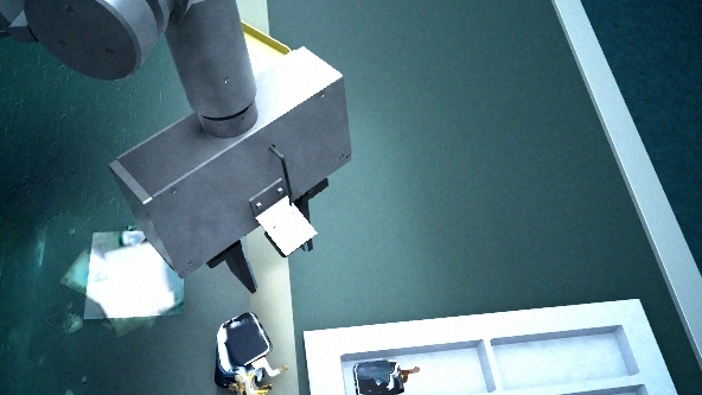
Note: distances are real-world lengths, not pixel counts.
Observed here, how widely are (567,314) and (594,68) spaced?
1.276 ft

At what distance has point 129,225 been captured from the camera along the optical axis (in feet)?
2.403

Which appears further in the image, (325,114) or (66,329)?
(66,329)

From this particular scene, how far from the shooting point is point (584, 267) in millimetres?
775

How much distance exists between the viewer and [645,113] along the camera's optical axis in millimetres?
908

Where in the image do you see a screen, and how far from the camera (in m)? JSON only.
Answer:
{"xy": [376, 373], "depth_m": 0.670}

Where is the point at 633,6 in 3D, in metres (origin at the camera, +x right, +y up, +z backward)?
(0.417, 0.282, -1.027)

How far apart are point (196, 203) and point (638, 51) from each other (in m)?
0.763

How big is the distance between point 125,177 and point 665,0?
917 mm

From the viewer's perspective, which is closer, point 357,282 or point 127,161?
point 127,161

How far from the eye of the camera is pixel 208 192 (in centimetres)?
43.4

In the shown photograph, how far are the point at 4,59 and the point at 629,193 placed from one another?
76.4 centimetres

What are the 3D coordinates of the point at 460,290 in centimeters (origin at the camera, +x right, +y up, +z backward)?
(11.6, -9.8, -74.3)

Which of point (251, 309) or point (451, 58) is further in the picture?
point (451, 58)

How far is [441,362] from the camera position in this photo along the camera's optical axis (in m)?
0.687

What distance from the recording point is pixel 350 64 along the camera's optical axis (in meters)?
0.908

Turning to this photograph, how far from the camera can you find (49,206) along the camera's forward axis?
0.734 m

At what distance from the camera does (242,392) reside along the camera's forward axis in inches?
25.22
